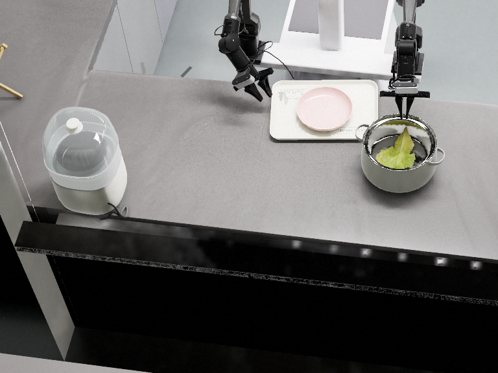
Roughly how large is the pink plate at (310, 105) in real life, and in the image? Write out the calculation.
True span ≈ 19.7 cm
Opposite edges: (296, 108), (352, 108)
Span in the image = 352 − 296 = 56 px
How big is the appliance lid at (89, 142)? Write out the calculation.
True span ≈ 24.2 cm
Opposite edges: (42, 142), (117, 142)
Span in the image = 117 − 42 = 75 px
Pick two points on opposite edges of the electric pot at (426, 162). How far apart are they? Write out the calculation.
True span ≈ 26.1 cm
Opposite edges: (361, 166), (436, 139)
Span in the image = √((436 − 361)² + (166 − 139)²) = 80 px
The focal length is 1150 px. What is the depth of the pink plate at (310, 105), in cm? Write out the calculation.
Depth = focal length × true span ÷ span in the image = 1150 × 19.7 ÷ 56 = 404.6 cm
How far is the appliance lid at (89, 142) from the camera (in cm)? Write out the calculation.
Depth = focal length × true span ÷ span in the image = 1150 × 24.2 ÷ 75 = 371.1 cm
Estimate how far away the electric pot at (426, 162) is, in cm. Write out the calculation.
Depth = focal length × true span ÷ span in the image = 1150 × 26.1 ÷ 80 = 375.2 cm
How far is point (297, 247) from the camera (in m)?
3.758
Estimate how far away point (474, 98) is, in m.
5.132
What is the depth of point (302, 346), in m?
4.376
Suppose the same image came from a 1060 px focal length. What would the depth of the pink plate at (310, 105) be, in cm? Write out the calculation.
Depth = focal length × true span ÷ span in the image = 1060 × 19.7 ÷ 56 = 372.9 cm
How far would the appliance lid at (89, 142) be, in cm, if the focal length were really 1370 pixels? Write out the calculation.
Depth = focal length × true span ÷ span in the image = 1370 × 24.2 ÷ 75 = 442.1 cm
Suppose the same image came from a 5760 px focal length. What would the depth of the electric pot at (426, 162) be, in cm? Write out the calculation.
Depth = focal length × true span ÷ span in the image = 5760 × 26.1 ÷ 80 = 1879.2 cm
